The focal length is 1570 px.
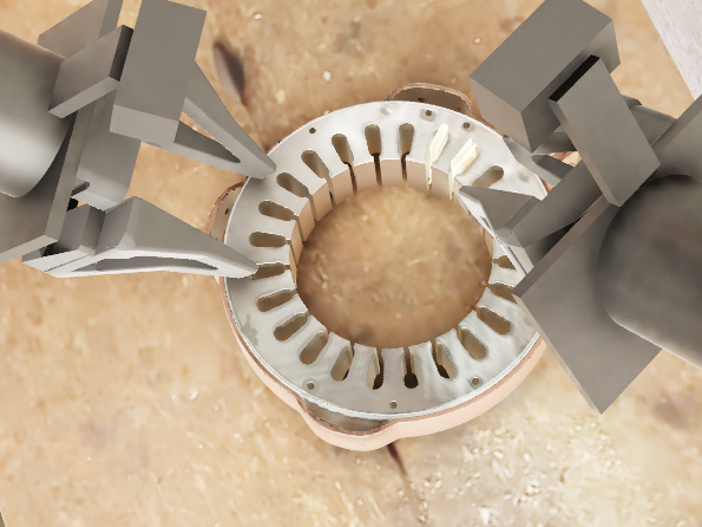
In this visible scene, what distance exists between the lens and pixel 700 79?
36.08 inches

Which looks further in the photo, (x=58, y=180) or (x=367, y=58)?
(x=367, y=58)

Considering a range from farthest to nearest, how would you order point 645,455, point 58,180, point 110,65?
point 645,455, point 58,180, point 110,65

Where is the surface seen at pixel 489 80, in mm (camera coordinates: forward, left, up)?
(477, -42, 56)

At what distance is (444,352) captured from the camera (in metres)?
0.641

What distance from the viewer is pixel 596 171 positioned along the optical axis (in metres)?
0.492

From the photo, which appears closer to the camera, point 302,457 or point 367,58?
point 302,457

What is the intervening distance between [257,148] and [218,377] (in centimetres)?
9.9

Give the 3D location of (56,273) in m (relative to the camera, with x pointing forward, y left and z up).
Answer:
(0.625, 0.117, -0.004)

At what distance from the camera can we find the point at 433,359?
0.633m

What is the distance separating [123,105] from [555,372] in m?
0.235

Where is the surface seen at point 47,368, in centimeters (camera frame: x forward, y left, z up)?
(67.5, 13.0, -4.5)

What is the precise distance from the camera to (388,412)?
626 millimetres

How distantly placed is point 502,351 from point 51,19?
0.274 metres

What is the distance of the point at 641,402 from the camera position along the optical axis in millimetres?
650

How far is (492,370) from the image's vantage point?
2.066ft

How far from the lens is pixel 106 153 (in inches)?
23.01

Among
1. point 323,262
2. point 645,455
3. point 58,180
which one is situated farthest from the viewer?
point 323,262

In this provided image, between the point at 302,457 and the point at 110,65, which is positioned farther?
the point at 302,457

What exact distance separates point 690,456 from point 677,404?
2.2cm

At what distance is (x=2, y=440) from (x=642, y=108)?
0.997ft

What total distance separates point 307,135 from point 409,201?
0.182ft

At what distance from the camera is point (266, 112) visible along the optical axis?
0.714 metres
